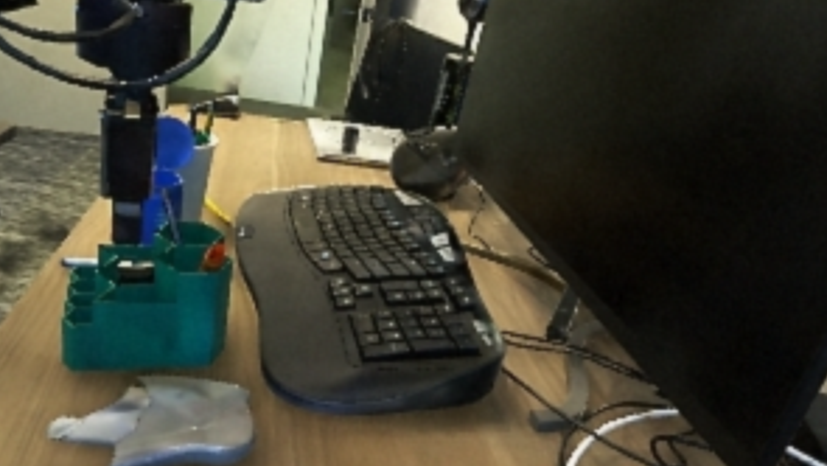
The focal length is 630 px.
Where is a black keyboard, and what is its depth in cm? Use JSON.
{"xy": [407, 287], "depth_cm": 60.3}
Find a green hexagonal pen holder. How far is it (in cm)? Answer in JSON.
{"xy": [166, 332], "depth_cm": 49.3}
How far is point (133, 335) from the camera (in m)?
0.485
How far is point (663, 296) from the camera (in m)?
0.427
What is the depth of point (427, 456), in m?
0.462
